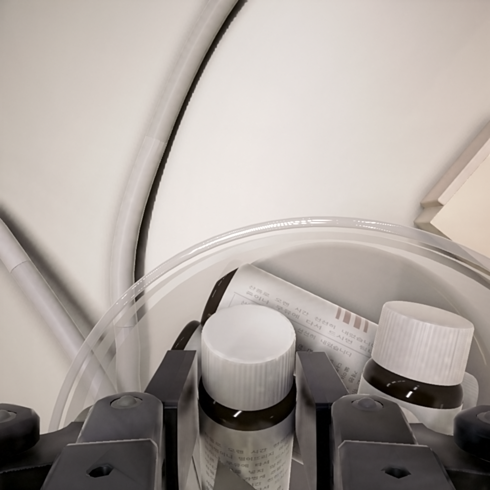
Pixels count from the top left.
Q1. How far should the hand move laterally to line up with point (16, 64)?
A. right by 3 inches
B. left by 3 inches
A1. B

Q2. What distance is point (118, 273) from the robot's fingertips, in inches? A rough figure will do.
A2. 2 inches.

Q3. gripper to point (254, 89) move?? left right up down fwd back
A. right by 0 inches; up by 3 inches; forward by 2 inches
B. right by 0 inches; down by 3 inches; forward by 2 inches
A3. A

Q4. Along the approach axis only, how far from the fingertips to point (16, 64)?
A. 2 inches
B. 1 inch
A4. A

